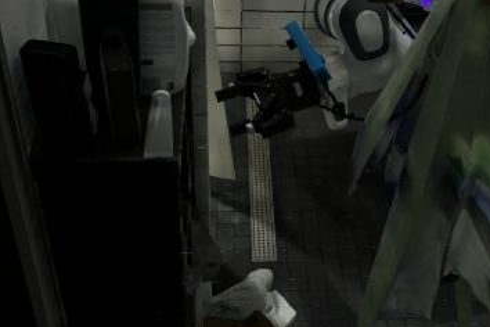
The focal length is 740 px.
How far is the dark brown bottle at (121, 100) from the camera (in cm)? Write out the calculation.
True span: about 14.6 cm
Edge pixels: (114, 48), (128, 146)
Span in the image = sqrt((128 - 114)^2 + (146 - 48)^2) = 99 px
Distance = focal length * true span / span in the image = 740 * 14.6 / 99 = 109.1 cm
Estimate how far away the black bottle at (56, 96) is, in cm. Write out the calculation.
True span: about 14.6 cm
Edge pixels: (45, 40), (65, 139)
Span in the image = sqrt((65 - 45)^2 + (139 - 40)^2) = 101 px
Distance = focal length * true span / span in the image = 740 * 14.6 / 101 = 107.0 cm
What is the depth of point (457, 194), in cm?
134.1
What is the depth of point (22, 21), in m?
1.017
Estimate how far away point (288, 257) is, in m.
2.155
